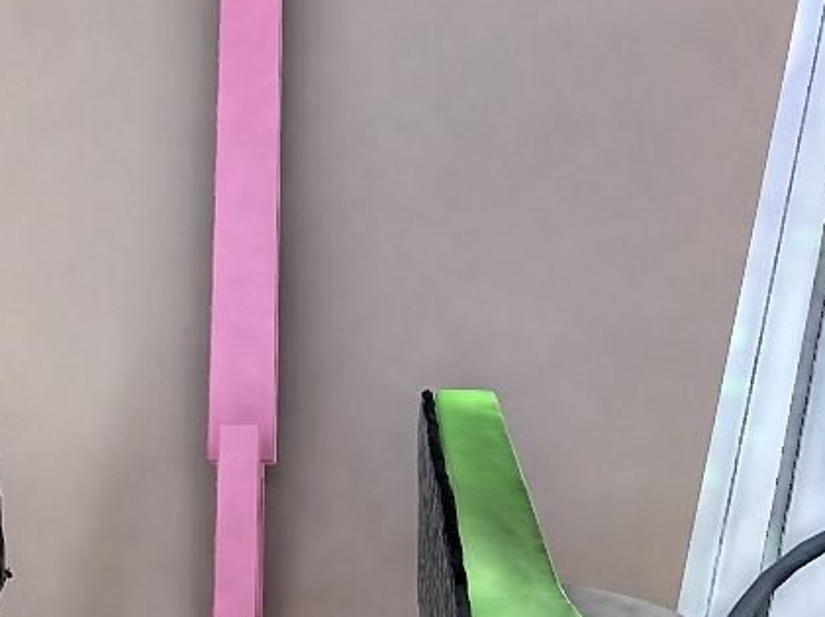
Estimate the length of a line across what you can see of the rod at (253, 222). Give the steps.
Real span ≈ 1.0 cm
Endpoints: (213, 222), (279, 223)
Apparent span = √((279 - 213)² + (223 - 222)²) = 66 px
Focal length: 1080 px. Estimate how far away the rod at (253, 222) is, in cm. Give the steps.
Depth = focal length × real span / apparent span = 1080 × 1.0 / 66 = 16.4 cm
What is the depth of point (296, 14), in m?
0.192
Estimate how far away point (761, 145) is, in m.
0.186
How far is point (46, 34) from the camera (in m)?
0.191
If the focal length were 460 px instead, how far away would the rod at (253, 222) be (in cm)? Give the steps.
Depth = focal length × real span / apparent span = 460 × 1.0 / 66 = 7.0 cm
